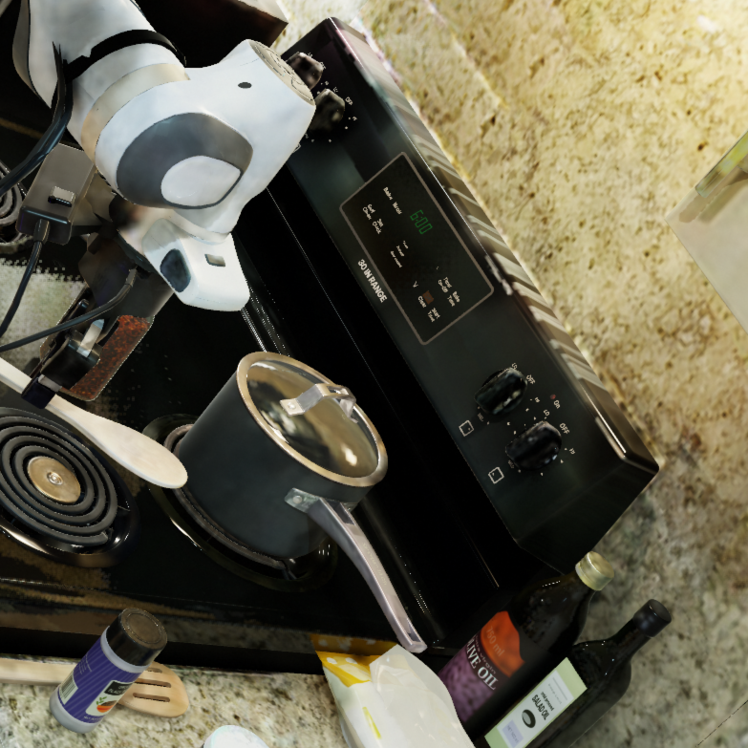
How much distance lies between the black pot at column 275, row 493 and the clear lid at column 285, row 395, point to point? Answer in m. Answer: 0.10
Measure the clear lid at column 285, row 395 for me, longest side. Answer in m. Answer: 0.18
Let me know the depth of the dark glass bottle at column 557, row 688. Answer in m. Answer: 1.59
